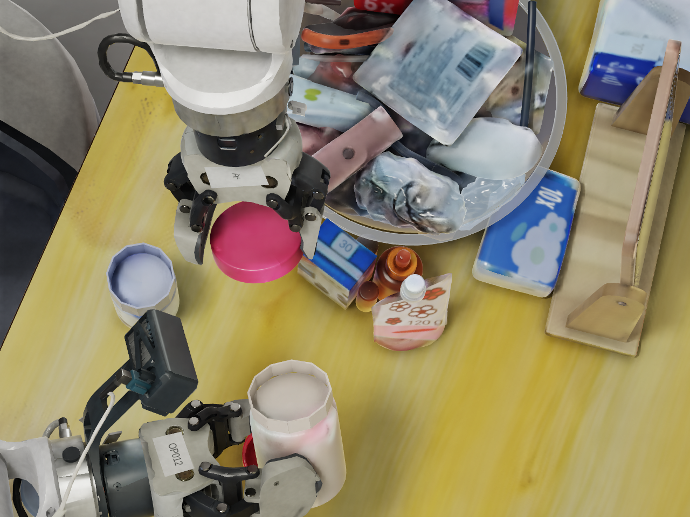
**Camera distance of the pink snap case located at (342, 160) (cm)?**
145 cm

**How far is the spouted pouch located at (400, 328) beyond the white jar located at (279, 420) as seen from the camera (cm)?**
21 cm

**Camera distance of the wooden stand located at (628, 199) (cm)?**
154 cm

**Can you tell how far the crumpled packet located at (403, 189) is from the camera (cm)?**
144 cm

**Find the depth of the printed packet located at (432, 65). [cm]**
146 cm

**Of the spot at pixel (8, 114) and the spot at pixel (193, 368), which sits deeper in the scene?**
The spot at pixel (8, 114)

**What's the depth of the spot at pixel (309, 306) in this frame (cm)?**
151 cm

